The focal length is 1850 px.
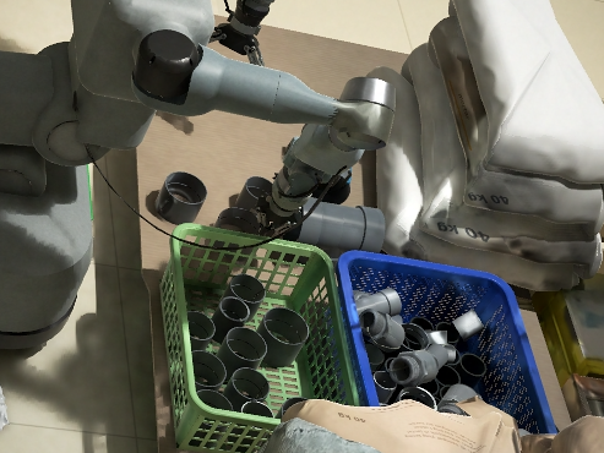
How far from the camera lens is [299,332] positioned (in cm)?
356.8

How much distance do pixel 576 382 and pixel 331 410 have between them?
0.946 meters

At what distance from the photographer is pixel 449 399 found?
11.236ft

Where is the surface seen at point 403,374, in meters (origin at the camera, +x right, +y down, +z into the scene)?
(0.191, 0.277, 3.472)

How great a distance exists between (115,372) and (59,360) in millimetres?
113

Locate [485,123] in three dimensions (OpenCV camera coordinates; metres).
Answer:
(0.369, -0.208, 3.711)

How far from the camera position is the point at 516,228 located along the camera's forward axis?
377.0 centimetres

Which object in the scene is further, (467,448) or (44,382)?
(44,382)

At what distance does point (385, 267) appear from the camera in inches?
143.09

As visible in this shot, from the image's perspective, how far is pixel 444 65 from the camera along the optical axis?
385.1cm

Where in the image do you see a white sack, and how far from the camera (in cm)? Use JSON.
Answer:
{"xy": [506, 49], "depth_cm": 371.0}

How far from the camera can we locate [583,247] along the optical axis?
3857 millimetres

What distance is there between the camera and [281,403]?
3481 millimetres

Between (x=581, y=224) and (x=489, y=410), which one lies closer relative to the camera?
(x=489, y=410)

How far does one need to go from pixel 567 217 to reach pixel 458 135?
0.277 m

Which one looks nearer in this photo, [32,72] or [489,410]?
[489,410]

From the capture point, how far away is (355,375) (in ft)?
11.356

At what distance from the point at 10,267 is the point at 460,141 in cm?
102.6

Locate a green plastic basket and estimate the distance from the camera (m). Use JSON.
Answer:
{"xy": [191, 411], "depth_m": 3.249}
